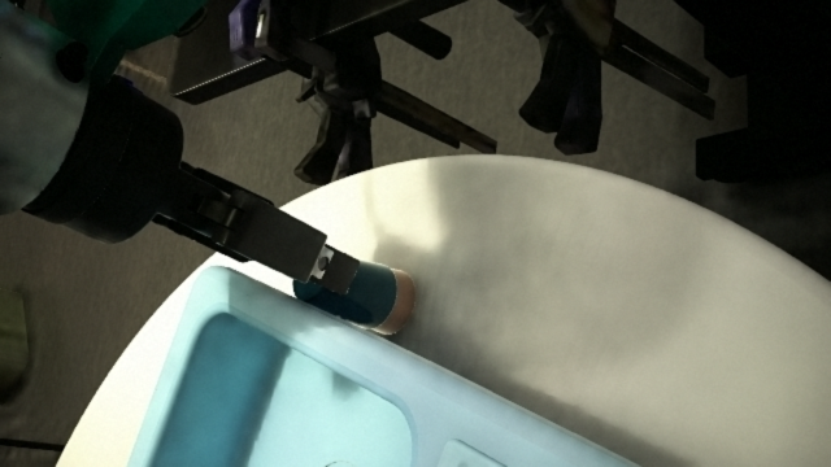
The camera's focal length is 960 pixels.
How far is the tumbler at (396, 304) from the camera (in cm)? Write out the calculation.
Real size ≈ 3.9 cm
Endpoints: (388, 334), (406, 273)
Size in pixels = √((406 − 388)² + (334 − 273)²) = 64 px
Distance = focal length × real size ÷ size in pixels = 960 × 3.9 ÷ 64 = 58.5 cm
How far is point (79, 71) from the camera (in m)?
0.412
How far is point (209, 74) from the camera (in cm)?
86.3
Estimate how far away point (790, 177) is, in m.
1.597
